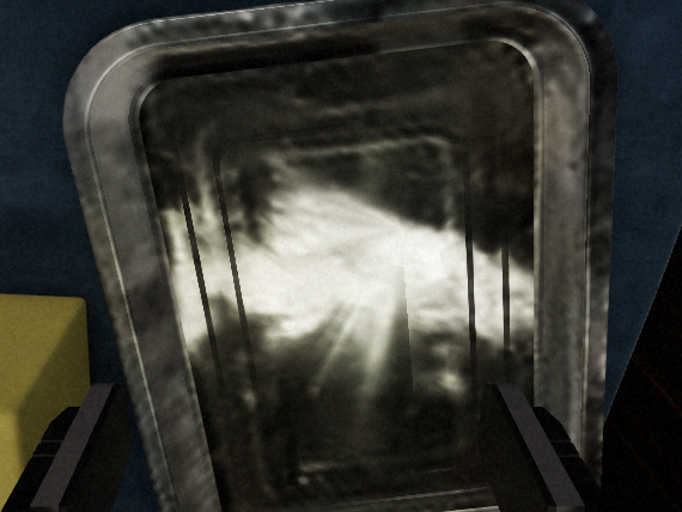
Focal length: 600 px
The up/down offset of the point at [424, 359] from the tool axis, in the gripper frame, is 5.1 cm down.
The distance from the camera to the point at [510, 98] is 21.7 cm.
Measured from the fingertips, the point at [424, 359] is 11.4 cm away.
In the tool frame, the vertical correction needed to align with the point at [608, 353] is 5.0 cm down.
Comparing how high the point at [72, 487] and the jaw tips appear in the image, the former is lower.
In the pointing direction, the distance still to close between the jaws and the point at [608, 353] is 9.1 cm.
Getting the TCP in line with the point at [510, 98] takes 7.5 cm to the right and 5.9 cm up.
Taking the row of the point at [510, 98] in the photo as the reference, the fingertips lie below it.
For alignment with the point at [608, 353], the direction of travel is right.
